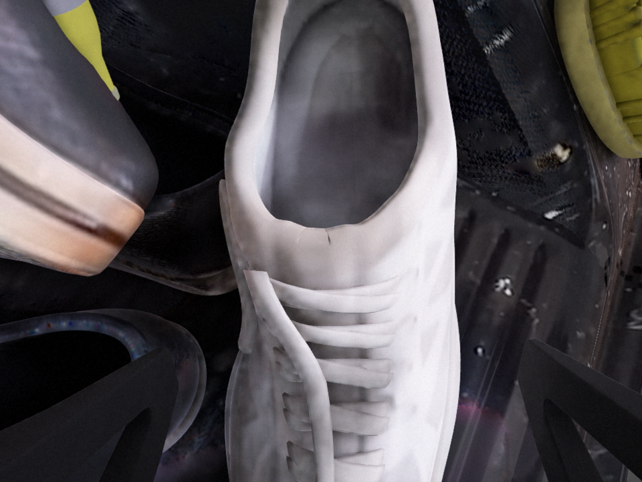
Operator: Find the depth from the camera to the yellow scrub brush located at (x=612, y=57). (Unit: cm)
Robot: Depth: 19.7 centimetres.
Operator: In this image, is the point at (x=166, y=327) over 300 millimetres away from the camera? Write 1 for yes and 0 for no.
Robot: 0
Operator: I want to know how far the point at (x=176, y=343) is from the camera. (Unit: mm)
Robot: About 159 millimetres from the camera.
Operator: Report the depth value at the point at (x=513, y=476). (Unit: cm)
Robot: I'd say 20.5 centimetres.
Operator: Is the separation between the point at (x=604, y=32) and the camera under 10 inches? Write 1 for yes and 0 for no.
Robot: 1
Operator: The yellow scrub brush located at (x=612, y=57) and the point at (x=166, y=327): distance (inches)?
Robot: I'd say 9.1 inches.
